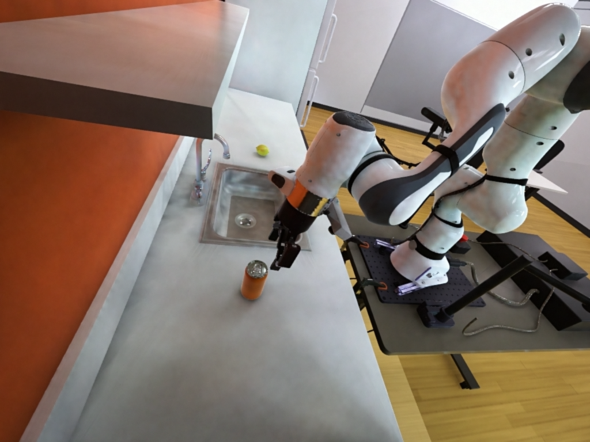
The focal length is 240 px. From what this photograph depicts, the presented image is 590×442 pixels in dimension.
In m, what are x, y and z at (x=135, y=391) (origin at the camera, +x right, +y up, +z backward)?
(-0.293, -0.315, -0.433)

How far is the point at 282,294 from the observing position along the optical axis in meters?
0.66

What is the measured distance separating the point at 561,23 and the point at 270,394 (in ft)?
2.58

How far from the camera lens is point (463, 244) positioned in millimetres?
1094

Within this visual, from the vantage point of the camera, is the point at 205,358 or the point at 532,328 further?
the point at 532,328

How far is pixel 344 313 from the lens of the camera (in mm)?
668

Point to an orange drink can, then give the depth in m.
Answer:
[257, 281], 0.563 m

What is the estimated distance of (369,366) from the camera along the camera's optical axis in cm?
58.0

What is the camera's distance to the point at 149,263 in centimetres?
62.0

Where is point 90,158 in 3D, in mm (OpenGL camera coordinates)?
(-325, 99, -373)

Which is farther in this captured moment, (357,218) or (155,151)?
(357,218)

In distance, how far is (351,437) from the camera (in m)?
0.47

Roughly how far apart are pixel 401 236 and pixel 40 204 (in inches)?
44.74

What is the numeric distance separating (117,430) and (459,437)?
1730 millimetres

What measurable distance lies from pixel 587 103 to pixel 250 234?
0.90 meters

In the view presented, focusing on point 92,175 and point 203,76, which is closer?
point 203,76

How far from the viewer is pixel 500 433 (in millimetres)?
1372

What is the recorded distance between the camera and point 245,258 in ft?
2.35
